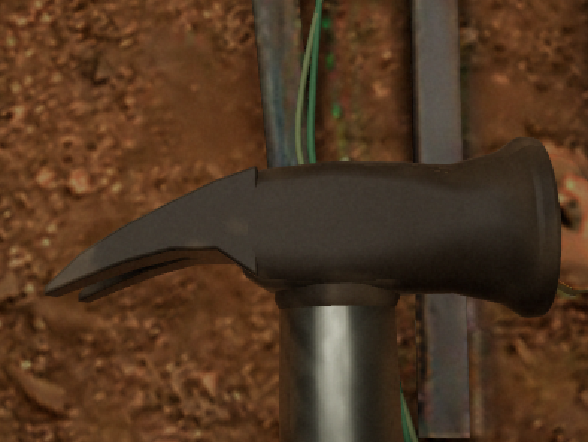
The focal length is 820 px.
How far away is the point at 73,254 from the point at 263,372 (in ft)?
0.284

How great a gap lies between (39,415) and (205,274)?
82mm

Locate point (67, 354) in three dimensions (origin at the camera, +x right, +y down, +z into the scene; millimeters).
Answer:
(-86, 51, 315)

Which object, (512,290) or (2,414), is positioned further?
(2,414)

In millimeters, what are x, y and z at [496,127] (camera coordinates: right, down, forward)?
(79, -36, 315)

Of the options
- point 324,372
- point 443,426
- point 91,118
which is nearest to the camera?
point 324,372

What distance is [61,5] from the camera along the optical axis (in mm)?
335

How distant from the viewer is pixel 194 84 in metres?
0.326

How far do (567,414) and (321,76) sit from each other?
158 millimetres

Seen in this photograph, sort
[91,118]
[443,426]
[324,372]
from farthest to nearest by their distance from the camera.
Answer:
[91,118] > [443,426] > [324,372]

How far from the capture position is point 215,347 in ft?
1.022

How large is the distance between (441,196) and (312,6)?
210 millimetres

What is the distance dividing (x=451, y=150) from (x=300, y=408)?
19.3cm

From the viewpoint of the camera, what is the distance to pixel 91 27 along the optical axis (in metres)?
0.333

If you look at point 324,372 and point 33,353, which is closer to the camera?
point 324,372

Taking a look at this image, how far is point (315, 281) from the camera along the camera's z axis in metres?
0.134

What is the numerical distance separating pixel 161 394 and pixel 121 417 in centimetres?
1.7

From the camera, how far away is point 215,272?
1.035 ft

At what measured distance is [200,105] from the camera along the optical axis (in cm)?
32.5

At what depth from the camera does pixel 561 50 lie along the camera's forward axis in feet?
1.047

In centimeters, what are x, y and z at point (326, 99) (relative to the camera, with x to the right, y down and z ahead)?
(1.3, -4.8, 32.2)

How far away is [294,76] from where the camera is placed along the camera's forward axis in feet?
1.029

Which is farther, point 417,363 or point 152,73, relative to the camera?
point 152,73
